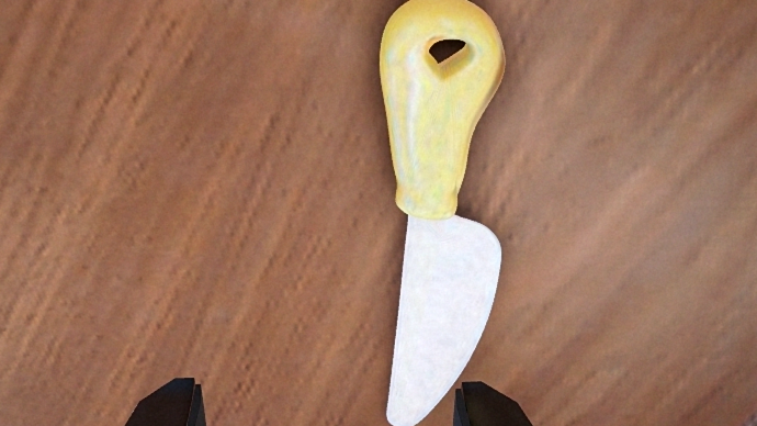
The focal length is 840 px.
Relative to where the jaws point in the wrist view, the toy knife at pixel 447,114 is five centimetres up.
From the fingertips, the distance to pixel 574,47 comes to eleven centimetres.
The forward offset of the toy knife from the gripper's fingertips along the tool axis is five centimetres.
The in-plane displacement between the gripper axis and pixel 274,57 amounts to one centimetre left and six centimetres up.
